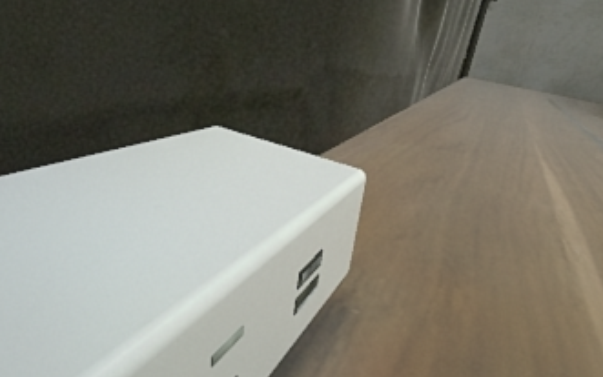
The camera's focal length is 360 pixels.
In this image, the depth of the point at 569,195 is roughly 272 mm.
Measured point to point, the point at 144,70 and the point at 569,195 are 307 mm apart.
The point at 394,135 is farther from the camera than the point at 113,86 by 227 mm.
The distance separating the point at 126,112 and the point at 490,30 is roughly 1367 mm.
The camera is separated from the point at 144,70 by 139 mm.
The direct distance between the point at 113,86 and the point at 394,135 works out to 281 mm.
Relative to the camera, the point at 490,30 sits at a depth of 1162 mm.
In camera coordinates, the point at 126,112 has a depth of 141 mm.
